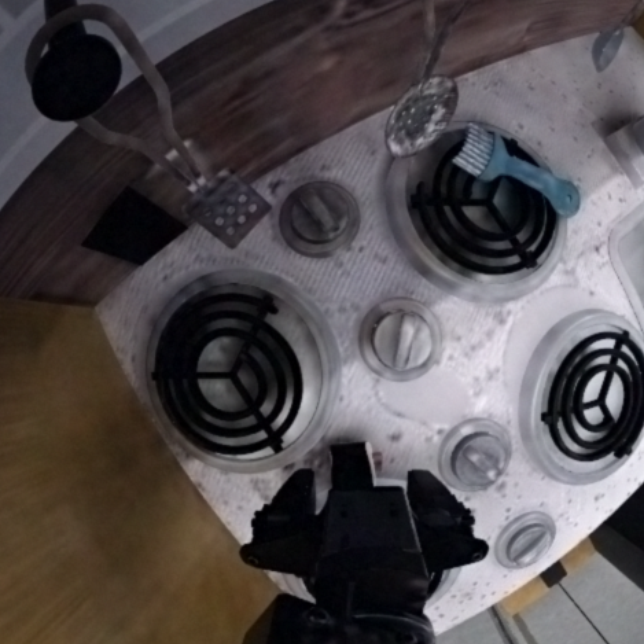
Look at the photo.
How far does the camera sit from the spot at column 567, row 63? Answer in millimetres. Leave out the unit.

215

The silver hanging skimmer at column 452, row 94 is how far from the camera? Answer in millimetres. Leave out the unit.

141

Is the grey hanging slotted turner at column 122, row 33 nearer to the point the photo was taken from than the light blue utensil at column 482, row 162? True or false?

true

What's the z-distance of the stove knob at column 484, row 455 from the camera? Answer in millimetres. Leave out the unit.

196

